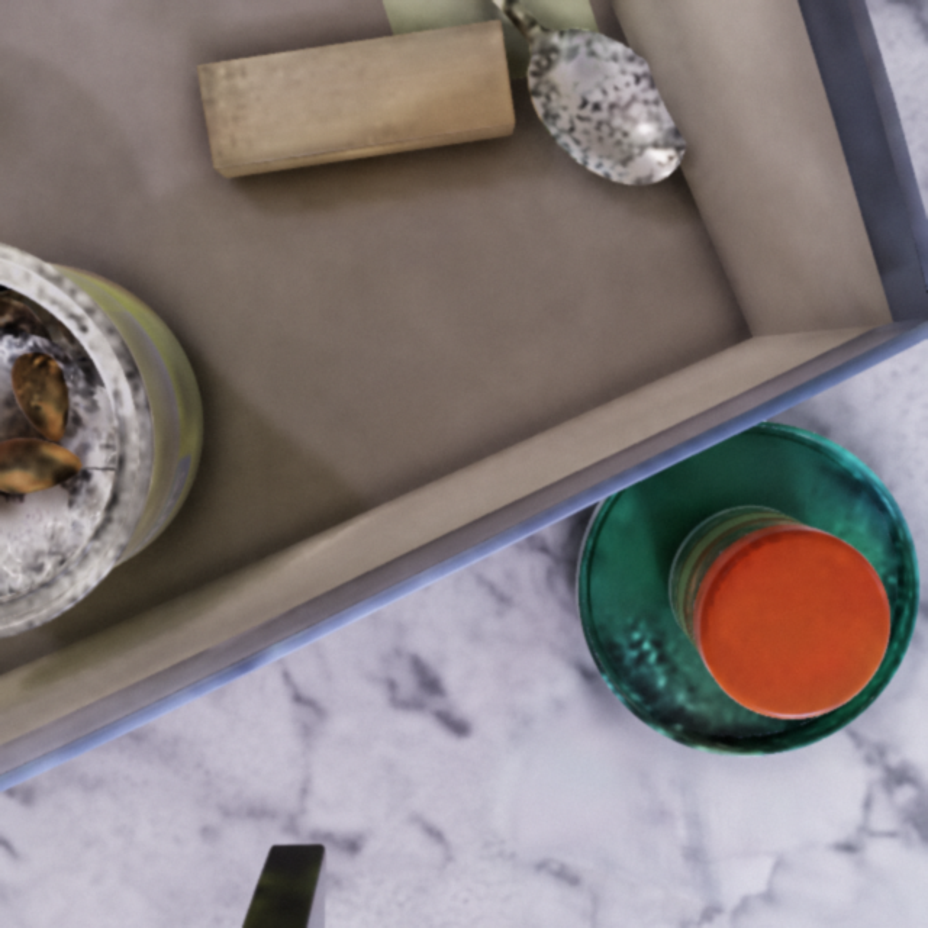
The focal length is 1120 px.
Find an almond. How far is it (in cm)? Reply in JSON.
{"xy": [55, 463], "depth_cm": 25.4}
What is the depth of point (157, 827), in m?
0.31
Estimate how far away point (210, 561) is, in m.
0.30
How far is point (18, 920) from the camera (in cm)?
31.3
